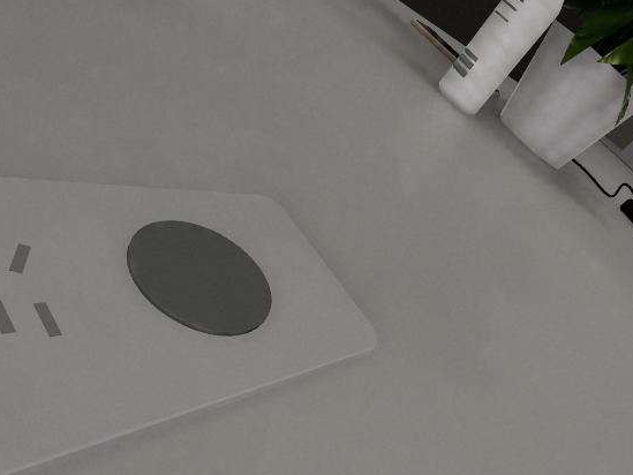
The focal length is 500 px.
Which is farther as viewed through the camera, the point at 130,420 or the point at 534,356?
the point at 534,356

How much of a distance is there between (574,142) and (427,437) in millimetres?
598

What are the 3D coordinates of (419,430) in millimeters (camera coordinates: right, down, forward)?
(26, 50, 120)

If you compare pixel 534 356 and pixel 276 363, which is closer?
pixel 276 363

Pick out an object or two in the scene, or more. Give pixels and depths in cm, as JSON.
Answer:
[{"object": "green plant", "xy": [565, 103], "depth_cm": 59.5}]

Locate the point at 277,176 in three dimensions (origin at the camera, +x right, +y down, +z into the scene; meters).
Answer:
(-0.013, -0.019, 0.180)

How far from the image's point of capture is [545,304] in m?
0.247

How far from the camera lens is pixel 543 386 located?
178 millimetres

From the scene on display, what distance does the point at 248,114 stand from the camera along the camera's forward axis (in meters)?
0.205

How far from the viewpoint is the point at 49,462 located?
68mm

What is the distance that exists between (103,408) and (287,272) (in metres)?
0.065

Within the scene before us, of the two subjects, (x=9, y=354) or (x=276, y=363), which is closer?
(x=9, y=354)

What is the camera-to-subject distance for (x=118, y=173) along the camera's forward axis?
0.131 meters

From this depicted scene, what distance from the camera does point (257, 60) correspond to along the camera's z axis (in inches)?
10.22

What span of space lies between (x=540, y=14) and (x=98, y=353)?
50.1 centimetres

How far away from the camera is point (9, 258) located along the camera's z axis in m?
0.090

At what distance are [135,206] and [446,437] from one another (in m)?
0.097

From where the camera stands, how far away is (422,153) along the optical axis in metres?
0.316
